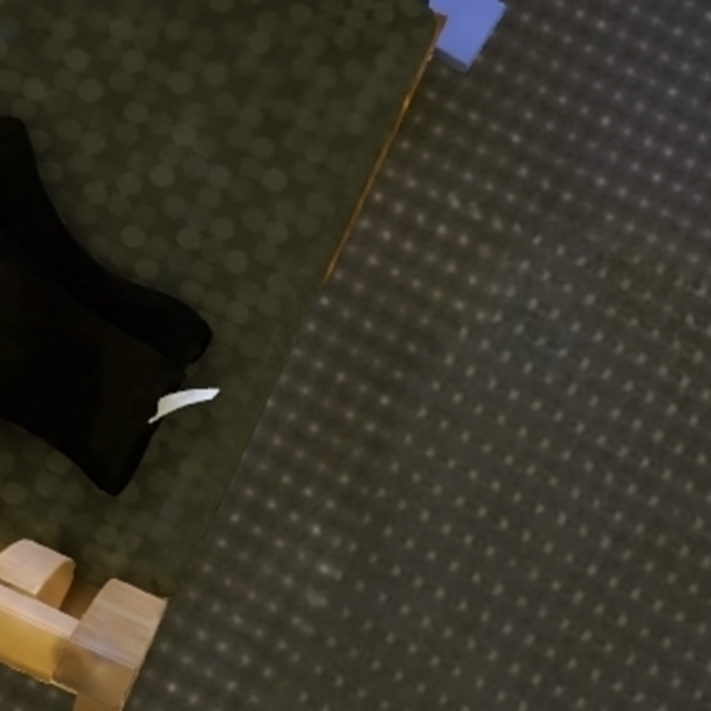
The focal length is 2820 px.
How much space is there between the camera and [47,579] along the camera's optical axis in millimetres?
1364

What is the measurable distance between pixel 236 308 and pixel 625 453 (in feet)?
2.603

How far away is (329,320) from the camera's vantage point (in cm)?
237.1

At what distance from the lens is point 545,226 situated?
2403 millimetres

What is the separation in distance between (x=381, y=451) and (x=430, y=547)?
90mm

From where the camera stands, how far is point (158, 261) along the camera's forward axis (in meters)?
1.646

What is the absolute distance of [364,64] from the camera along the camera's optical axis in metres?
1.684

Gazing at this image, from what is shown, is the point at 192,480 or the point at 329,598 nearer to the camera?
the point at 192,480

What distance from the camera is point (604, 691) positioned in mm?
2340

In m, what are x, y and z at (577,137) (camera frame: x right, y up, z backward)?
(0.189, 0.186, -2.419)

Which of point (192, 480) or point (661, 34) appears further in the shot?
point (661, 34)

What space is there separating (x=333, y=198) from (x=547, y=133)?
2.545ft

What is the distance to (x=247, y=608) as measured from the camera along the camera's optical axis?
2.322 m

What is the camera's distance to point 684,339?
239.8cm

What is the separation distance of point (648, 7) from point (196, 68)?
0.861 meters

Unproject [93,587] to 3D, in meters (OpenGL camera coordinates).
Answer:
(-0.155, -0.138, -1.671)
